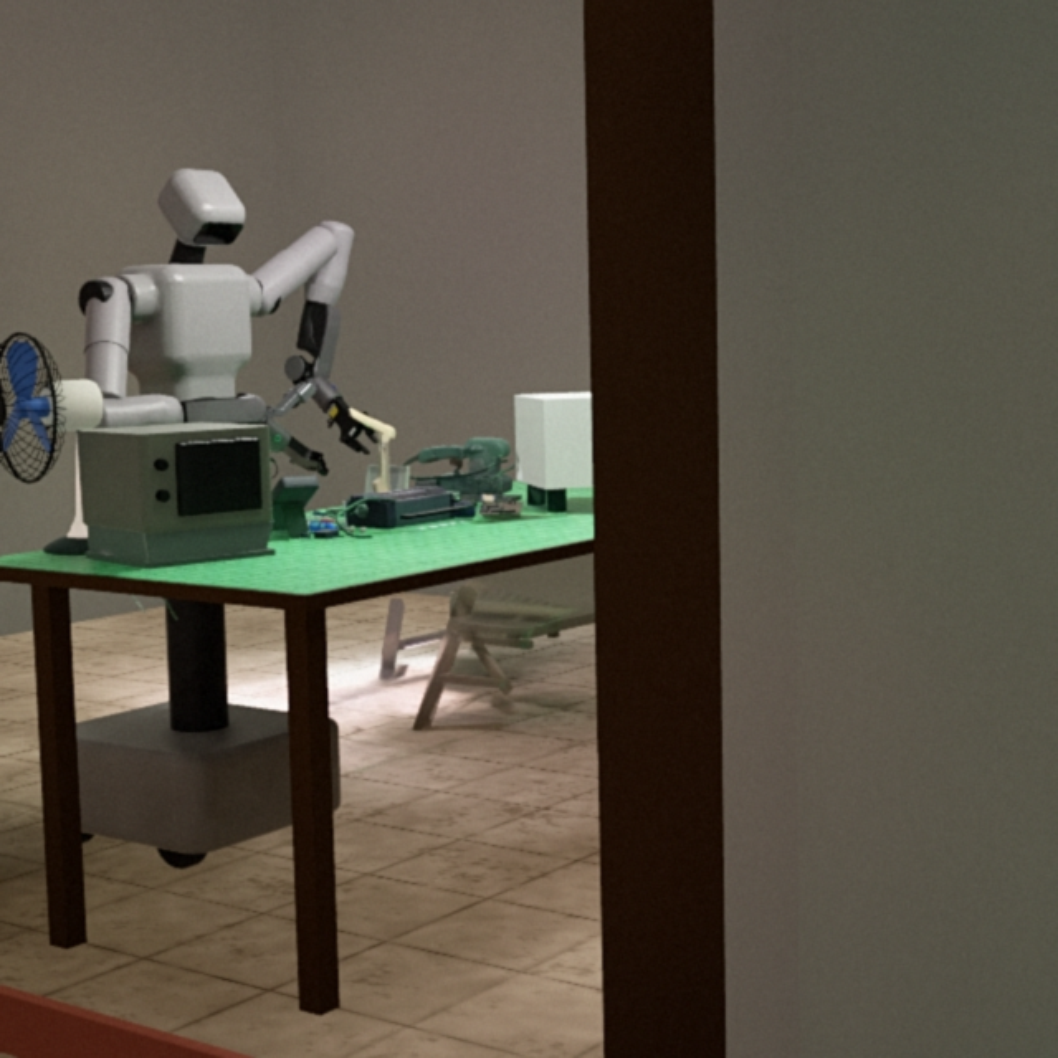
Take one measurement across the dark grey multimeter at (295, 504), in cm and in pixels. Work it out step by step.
Actual span: about 12.7 cm
Opposite edges: (295, 476), (295, 538)
Span in pixels = 538 - 476 = 62 px
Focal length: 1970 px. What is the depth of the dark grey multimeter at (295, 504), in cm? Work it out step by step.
Distance = focal length * actual span / span in pixels = 1970 * 12.7 / 62 = 403.5 cm
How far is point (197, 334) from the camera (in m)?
4.161
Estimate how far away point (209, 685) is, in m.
4.296
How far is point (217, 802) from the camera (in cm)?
409.4
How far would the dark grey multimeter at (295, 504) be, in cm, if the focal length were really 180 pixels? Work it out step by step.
Distance = focal length * actual span / span in pixels = 180 * 12.7 / 62 = 36.9 cm
